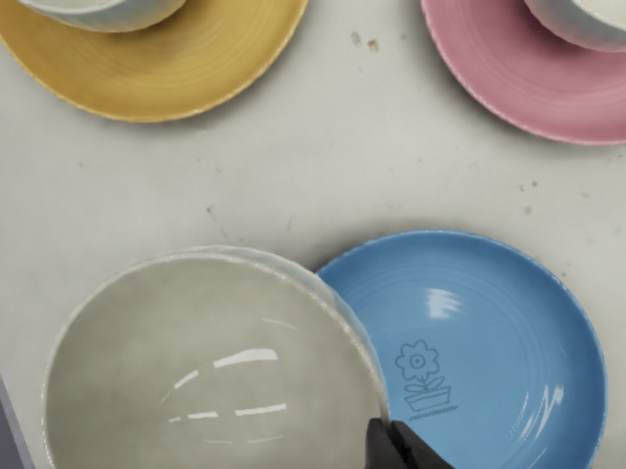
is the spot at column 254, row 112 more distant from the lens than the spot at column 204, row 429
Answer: Yes
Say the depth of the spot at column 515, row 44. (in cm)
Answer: 22.3 centimeters
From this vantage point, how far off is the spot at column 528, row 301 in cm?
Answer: 23.1 centimeters
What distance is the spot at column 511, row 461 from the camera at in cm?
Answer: 24.4 centimeters
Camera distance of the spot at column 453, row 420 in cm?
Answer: 24.9 centimeters
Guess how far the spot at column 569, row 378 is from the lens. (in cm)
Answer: 23.0 centimeters
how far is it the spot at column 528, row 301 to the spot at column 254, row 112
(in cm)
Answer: 20.4 centimeters
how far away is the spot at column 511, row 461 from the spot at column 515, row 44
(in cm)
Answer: 25.6 centimeters
